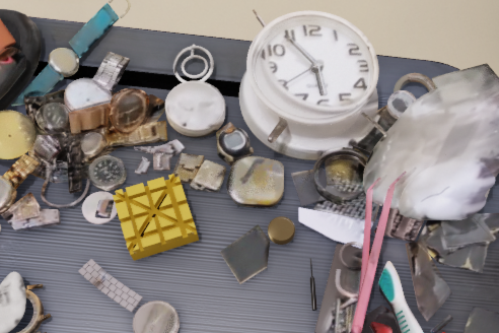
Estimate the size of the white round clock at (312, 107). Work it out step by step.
Actual size ≈ 11.9 cm
Edge pixels: (311, 160), (314, 11)
Apparent size = √((314 − 311)² + (160 − 11)²) = 149 px
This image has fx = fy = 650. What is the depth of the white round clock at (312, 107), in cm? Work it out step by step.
Depth = focal length × actual size / apparent size = 650 × 11.9 / 149 = 51.9 cm
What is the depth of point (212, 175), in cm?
50.8
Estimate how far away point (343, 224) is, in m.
0.501
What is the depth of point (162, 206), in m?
0.479
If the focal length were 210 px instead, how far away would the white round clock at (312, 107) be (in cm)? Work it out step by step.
Depth = focal length × actual size / apparent size = 210 × 11.9 / 149 = 16.8 cm
